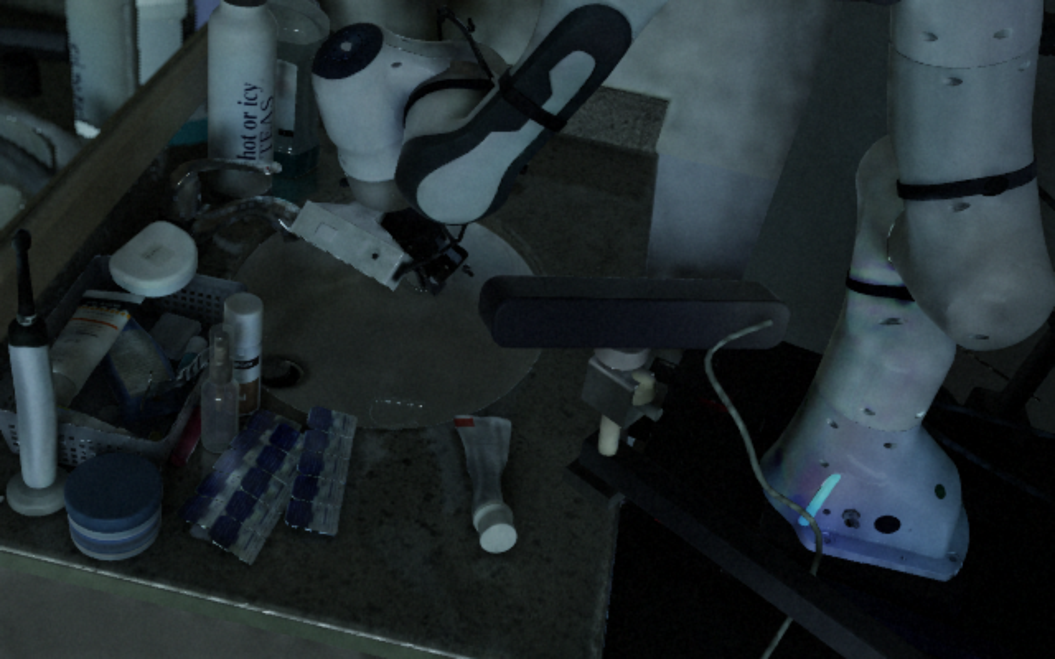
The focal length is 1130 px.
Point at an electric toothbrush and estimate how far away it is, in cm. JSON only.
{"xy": [37, 457], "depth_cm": 90.2}
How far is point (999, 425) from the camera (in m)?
1.370
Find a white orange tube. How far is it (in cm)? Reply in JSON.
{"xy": [93, 330], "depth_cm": 102.9}
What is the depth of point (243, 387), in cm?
102.7
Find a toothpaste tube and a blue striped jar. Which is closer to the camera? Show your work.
Toothpaste tube: at (483, 440), depth ≈ 106.0 cm
Blue striped jar: at (126, 521), depth ≈ 87.4 cm
Depths: 87.4 < 106.0
Answer: blue striped jar
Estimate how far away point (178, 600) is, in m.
0.901
